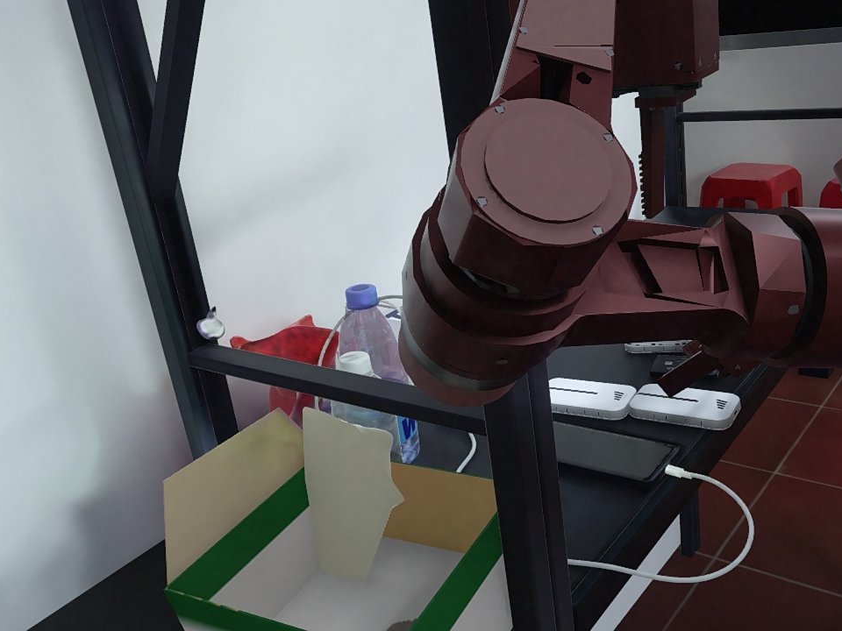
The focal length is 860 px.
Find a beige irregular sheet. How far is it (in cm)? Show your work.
Position in the image: (354, 470)
Edges: (343, 420), (368, 574)
Apparent size = sqrt((368 - 343)**2 + (574 - 420)**2) = 156 px
Real size ~ 13.6 cm
Depth = focal length * real size / apparent size = 860 * 13.6 / 156 = 75.0 cm
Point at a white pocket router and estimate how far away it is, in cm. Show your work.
Position in the image: (715, 411)
Edges: (632, 399), (737, 412)
Apparent size = sqrt((737 - 632)**2 + (412 - 399)**2) = 106 px
Real size ~ 10.8 cm
Depth = focal length * real size / apparent size = 860 * 10.8 / 106 = 87.6 cm
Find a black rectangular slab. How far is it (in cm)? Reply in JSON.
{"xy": [599, 453], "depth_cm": 85.4}
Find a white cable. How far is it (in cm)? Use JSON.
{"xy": [712, 576], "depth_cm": 70.3}
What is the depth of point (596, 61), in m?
0.324
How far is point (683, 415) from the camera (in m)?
0.891
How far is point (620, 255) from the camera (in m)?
0.374
